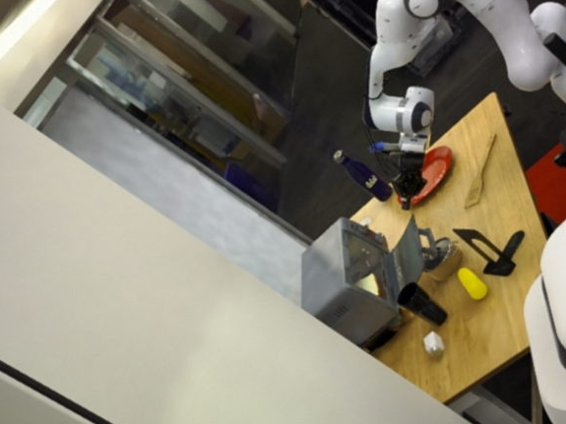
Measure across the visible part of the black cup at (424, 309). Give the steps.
True size: about 14.3 cm
Opposite edges: (402, 288), (440, 325)
Apparent size = sqrt((440 - 402)^2 + (325 - 288)^2) = 53 px
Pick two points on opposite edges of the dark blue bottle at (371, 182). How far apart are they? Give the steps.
True size: about 22.1 cm
Opposite edges: (344, 160), (389, 196)
Apparent size = sqrt((389 - 344)^2 + (196 - 160)^2) = 58 px
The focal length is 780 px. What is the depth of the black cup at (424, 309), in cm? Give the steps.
Distance from the camera = focal length * true size / apparent size = 780 * 14.3 / 53 = 210.5 cm
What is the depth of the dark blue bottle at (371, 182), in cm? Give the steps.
Distance from the camera = focal length * true size / apparent size = 780 * 22.1 / 58 = 297.2 cm
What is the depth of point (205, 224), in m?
2.561
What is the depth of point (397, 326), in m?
2.301
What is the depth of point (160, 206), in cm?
246.7
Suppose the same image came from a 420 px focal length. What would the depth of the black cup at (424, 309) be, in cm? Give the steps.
Distance from the camera = focal length * true size / apparent size = 420 * 14.3 / 53 = 113.3 cm
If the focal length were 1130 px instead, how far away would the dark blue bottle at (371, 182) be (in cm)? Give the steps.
Distance from the camera = focal length * true size / apparent size = 1130 * 22.1 / 58 = 430.6 cm
